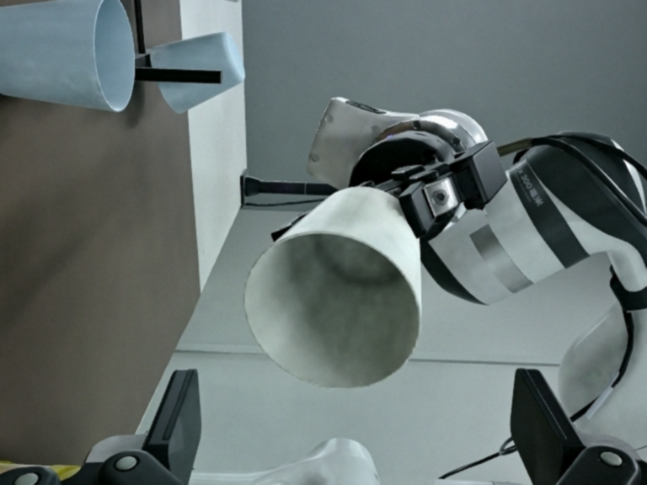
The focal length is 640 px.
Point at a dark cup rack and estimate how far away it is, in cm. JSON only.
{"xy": [177, 76], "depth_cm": 63.1}
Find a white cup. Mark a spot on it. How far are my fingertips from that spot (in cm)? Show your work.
Where the fingertips would meet: pixel (356, 374), depth ≈ 19.3 cm
White cup: pixel (363, 250), depth ≈ 34.2 cm
Ahead = object depth - fingertip depth = 34.2 - 19.3 = 14.9 cm
Right of the fingertips ≈ 1.1 cm
Down from the fingertips ≈ -3.5 cm
Straight-line distance = sqrt(ahead^2 + right^2 + down^2) = sqrt(14.9^2 + 1.1^2 + (-3.5)^2) = 15.3 cm
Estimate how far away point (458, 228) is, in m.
0.539
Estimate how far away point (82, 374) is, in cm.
60.7
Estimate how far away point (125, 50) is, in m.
0.472
